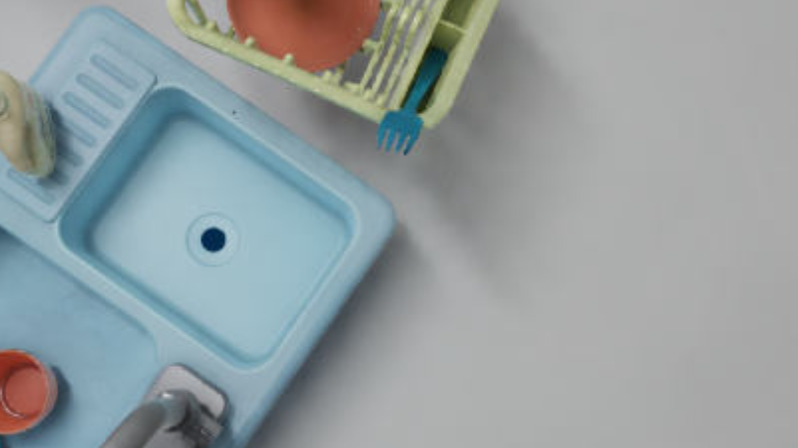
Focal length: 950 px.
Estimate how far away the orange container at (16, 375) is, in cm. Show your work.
True span ≈ 5.8 cm
Edge pixels: (8, 350), (8, 433)
Apparent span = 433 - 350 = 83 px
Distance = focal length × true span / apparent span = 950 × 5.8 / 83 = 66.4 cm
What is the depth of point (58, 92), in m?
0.646
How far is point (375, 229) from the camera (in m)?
0.641
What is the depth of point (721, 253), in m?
0.739
